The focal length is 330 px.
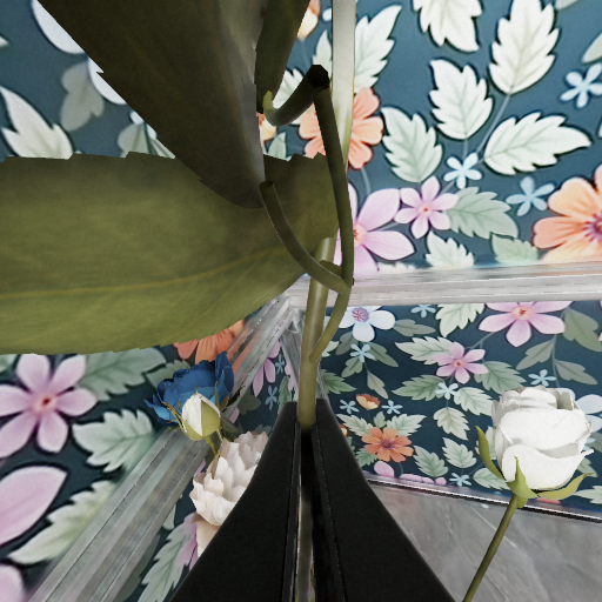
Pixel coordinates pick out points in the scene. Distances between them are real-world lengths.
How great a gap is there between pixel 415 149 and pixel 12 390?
376 millimetres

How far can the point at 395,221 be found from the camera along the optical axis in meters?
0.378

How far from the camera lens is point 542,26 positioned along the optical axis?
261 millimetres

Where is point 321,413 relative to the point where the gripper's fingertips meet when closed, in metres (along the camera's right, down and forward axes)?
(0.004, -0.006, -0.011)

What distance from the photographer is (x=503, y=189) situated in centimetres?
32.8

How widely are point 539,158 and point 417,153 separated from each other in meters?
0.107

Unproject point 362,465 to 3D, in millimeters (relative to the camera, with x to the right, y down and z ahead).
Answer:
(118, 313, 629)

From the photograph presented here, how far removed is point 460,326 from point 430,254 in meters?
0.108

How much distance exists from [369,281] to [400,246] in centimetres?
5.7

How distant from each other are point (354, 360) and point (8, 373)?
41.0cm

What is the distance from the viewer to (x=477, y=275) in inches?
14.60

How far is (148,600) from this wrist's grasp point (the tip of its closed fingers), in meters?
0.305

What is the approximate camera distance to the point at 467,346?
43.5 cm

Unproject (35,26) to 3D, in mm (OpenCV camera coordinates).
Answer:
(-164, -170, 204)

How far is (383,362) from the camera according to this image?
19.40 inches

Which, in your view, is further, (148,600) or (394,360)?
(394,360)

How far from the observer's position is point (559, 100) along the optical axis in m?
0.281

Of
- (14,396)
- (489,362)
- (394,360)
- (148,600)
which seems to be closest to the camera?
(14,396)

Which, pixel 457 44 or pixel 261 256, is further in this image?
pixel 457 44

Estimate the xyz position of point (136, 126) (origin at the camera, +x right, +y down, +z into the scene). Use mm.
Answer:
(-134, -143, 270)

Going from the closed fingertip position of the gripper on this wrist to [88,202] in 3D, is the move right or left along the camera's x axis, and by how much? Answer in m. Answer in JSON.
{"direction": "left", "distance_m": 0.026}

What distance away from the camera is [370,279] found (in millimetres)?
412

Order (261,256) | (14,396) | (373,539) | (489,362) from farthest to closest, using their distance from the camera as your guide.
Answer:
(489,362) > (14,396) > (261,256) > (373,539)

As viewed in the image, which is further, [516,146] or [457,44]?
[516,146]

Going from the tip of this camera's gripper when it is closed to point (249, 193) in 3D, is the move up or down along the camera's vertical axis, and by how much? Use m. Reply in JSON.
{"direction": "up", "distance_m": 0.044}

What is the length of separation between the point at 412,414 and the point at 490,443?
122mm

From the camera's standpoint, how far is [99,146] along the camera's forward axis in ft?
0.786
